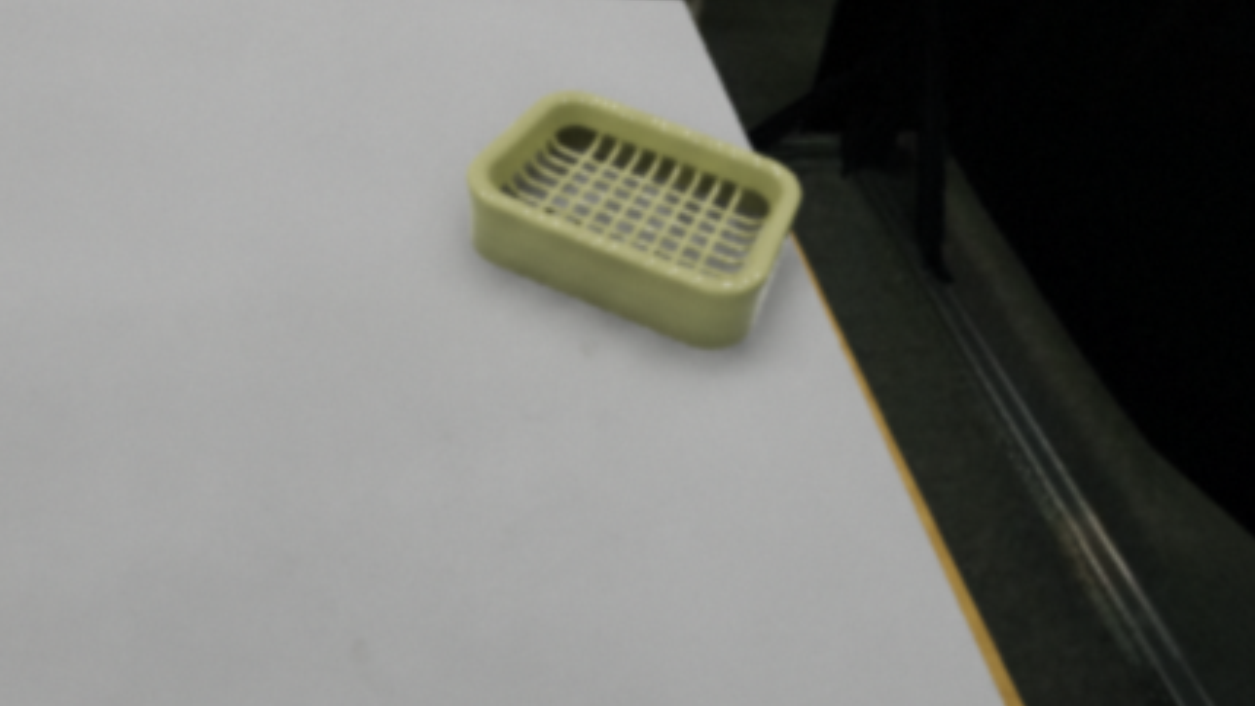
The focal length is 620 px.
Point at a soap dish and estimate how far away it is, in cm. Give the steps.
Position in the image: (623, 287)
Edge pixels: (481, 149), (775, 271)
Span in pixels = sqrt((775 - 481)^2 + (271 - 149)^2) = 318 px
Actual span: about 12.4 cm
Distance from the camera = focal length * actual span / span in pixels = 620 * 12.4 / 318 = 24.2 cm
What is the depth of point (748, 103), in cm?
155.3
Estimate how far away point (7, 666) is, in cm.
14.7
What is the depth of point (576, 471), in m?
0.20
